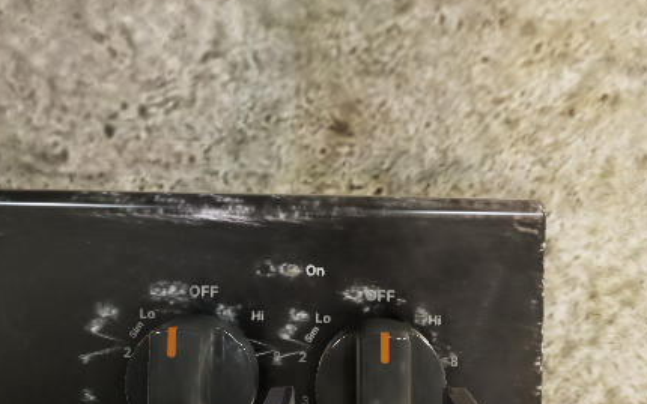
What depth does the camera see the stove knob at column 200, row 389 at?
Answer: 166mm.
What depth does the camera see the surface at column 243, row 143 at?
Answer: 280mm.
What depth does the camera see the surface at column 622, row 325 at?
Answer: 288mm.
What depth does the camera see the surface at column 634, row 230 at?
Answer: 277mm.
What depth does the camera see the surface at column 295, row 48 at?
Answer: 268mm.
